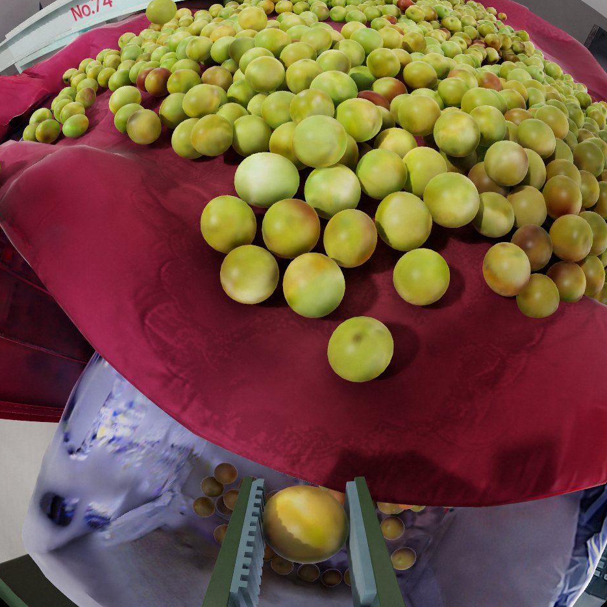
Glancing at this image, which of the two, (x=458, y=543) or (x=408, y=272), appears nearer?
(x=408, y=272)

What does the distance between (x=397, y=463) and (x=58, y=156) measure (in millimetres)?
275

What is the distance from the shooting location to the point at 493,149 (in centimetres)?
14.9

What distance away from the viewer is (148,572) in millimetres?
180

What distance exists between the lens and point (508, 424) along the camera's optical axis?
0.107m

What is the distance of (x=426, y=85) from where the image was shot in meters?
0.212

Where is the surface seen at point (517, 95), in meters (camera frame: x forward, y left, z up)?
(0.186, -0.211, 0.203)

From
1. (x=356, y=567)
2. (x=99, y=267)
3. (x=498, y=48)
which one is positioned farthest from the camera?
(x=498, y=48)

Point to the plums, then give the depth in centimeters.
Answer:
(217, 486), 34.3 centimeters

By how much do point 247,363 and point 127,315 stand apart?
64 millimetres

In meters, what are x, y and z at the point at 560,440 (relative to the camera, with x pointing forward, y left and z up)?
(0.090, -0.118, -0.065)

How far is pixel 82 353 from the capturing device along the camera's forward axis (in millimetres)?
447

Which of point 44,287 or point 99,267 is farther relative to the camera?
point 44,287

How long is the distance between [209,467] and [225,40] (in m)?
0.552

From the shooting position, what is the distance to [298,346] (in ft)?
0.516

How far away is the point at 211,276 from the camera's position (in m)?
0.163

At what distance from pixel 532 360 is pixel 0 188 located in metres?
0.384

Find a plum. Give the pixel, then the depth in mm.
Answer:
(302, 537), 71 mm

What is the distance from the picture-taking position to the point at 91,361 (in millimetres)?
172
